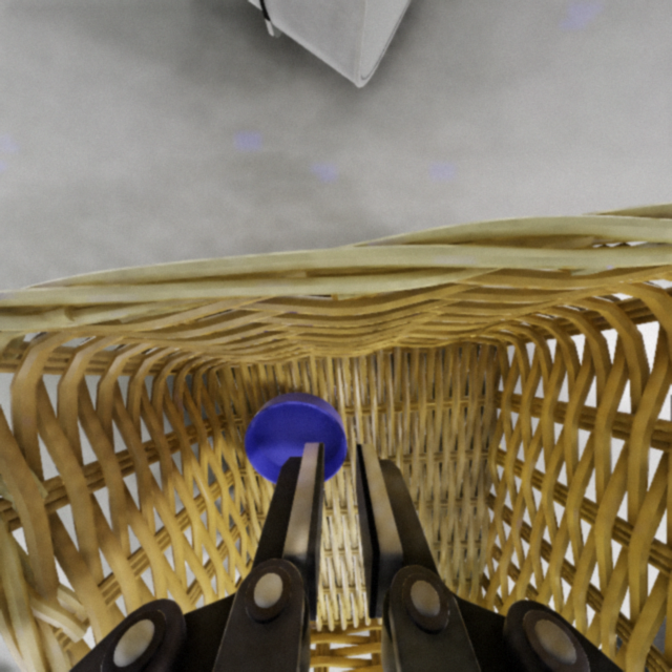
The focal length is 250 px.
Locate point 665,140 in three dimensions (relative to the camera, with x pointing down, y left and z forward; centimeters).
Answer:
(-6.6, -11.0, 8.3)

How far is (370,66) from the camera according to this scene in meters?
0.061

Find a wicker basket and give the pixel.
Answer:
[398, 313]

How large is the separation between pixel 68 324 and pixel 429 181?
0.103 meters

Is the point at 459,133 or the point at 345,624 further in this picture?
the point at 345,624

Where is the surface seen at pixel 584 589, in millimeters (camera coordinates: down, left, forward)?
(84, -82, 82)

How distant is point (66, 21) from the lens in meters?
0.077

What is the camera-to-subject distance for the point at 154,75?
0.080m

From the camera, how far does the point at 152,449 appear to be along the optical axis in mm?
80

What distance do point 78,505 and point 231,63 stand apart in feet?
0.436

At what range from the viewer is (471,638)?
42 mm

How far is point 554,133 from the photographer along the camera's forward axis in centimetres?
8.3

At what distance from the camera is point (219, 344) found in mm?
64

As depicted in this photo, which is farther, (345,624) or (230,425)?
(345,624)

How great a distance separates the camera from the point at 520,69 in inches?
3.11

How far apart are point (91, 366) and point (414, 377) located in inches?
3.97

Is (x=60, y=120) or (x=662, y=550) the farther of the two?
(x=60, y=120)

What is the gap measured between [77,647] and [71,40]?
0.173m
